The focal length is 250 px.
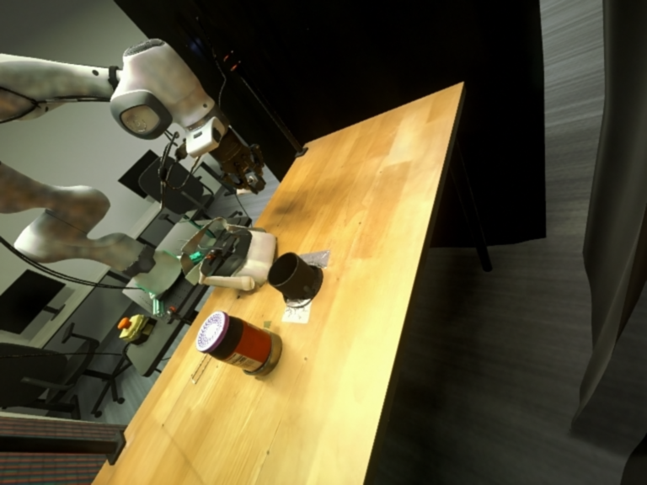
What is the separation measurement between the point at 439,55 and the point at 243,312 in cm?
83.8

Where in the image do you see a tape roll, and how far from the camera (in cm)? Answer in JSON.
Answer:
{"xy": [275, 346], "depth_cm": 45.0}

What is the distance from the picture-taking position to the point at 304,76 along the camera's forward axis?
84.3cm

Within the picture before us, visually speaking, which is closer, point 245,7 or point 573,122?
point 245,7

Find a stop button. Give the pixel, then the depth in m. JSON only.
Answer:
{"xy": [137, 333], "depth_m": 0.821}

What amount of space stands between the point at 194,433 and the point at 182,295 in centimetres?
49.5

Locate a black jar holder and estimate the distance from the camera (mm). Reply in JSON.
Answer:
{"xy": [293, 281], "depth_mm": 468}

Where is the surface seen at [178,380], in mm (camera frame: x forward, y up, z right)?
(587, -327, -345)

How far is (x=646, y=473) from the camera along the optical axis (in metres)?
0.493

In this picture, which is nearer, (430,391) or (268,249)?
(268,249)

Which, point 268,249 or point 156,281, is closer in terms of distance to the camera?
point 268,249

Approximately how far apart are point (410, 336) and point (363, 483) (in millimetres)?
997

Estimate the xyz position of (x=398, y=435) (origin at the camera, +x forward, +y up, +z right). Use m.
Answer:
(0.991, -0.776, 0.303)

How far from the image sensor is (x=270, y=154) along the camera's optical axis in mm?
1189

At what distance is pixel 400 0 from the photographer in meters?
0.592

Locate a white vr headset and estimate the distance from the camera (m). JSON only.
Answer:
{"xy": [259, 257], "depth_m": 0.618}

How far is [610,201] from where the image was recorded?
0.622 meters

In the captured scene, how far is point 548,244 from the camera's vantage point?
108.1 centimetres

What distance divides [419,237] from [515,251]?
1.014 metres

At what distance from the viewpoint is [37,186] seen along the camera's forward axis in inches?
25.23

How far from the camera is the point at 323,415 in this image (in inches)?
13.69
